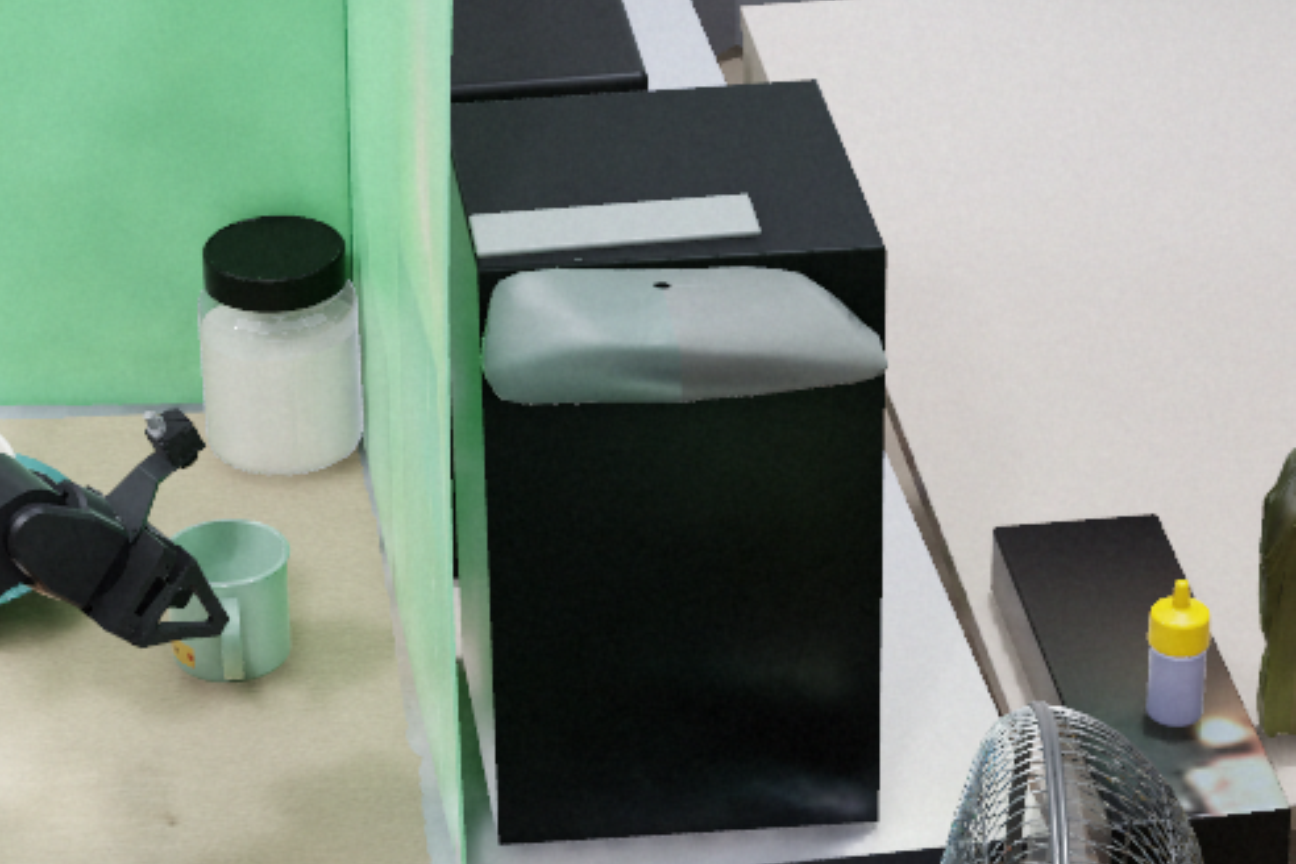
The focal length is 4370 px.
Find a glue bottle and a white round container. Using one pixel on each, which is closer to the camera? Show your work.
Glue bottle: at (1176, 680), depth ≈ 280.5 cm
White round container: at (306, 380), depth ≈ 319.3 cm
Comparison: 280.5 < 319.3
Answer: glue bottle
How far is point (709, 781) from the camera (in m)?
2.795
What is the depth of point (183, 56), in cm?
319.7
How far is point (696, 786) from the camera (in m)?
2.797
